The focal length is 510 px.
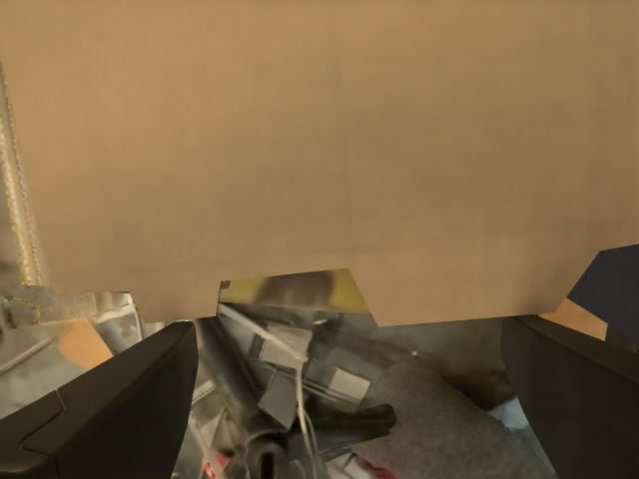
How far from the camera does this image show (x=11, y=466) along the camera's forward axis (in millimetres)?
53

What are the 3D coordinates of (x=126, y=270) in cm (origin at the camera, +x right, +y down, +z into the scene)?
(-3.7, 0.6, 9.8)

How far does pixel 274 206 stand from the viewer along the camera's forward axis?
0.10m

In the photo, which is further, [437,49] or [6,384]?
[6,384]

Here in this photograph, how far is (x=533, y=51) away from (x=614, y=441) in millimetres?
66

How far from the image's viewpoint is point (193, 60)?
0.295ft

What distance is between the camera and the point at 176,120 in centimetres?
9.2

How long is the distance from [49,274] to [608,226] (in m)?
0.15

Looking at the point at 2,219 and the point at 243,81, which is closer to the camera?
the point at 243,81

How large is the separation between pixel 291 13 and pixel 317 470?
3.328 ft

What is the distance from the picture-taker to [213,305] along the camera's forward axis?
0.10 m

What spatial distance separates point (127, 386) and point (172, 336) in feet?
0.07

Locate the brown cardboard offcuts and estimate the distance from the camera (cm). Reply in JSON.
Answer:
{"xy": [79, 343], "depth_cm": 86.5}

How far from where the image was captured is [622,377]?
0.239 feet

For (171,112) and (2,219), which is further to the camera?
(2,219)

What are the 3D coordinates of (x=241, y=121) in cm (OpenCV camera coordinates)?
(-1.4, -2.2, 9.2)

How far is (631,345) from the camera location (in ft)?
3.11

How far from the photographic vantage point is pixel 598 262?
10.48 inches
